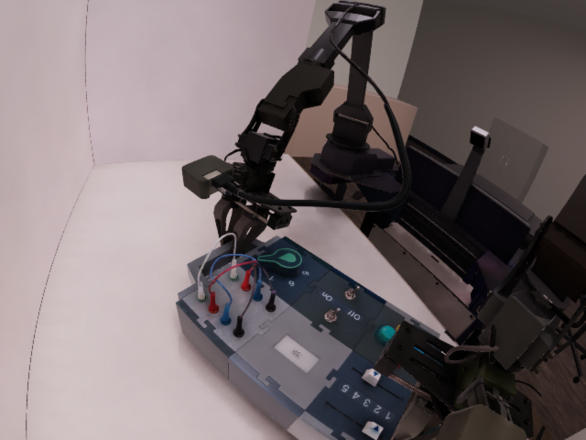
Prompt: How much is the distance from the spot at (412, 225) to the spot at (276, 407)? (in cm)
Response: 61.8 cm

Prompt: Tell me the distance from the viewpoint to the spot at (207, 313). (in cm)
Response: 31.1 cm

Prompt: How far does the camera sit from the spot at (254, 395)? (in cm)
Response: 27.5 cm

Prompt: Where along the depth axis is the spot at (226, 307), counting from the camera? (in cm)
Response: 29.1 cm

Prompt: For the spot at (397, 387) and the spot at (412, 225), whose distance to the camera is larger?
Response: the spot at (412, 225)

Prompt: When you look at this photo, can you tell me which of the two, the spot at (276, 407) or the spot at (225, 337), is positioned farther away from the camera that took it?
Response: the spot at (225, 337)

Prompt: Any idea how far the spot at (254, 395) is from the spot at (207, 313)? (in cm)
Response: 11.5 cm

